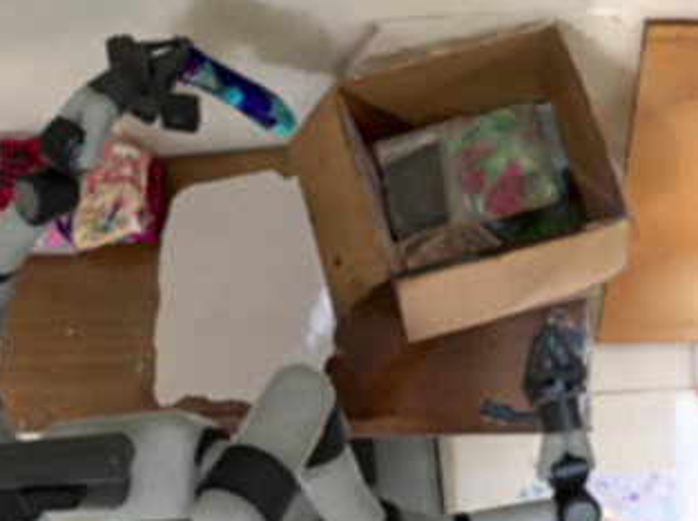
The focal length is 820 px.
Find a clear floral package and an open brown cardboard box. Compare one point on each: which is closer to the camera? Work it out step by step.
Clear floral package: at (485, 168), depth ≈ 126.0 cm
Open brown cardboard box: at (424, 301), depth ≈ 111.8 cm
Comparison: 111.8 < 126.0
Closer to the camera: open brown cardboard box
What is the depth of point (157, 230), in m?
1.591
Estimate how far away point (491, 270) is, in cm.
108.8
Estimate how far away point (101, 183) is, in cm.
147.4
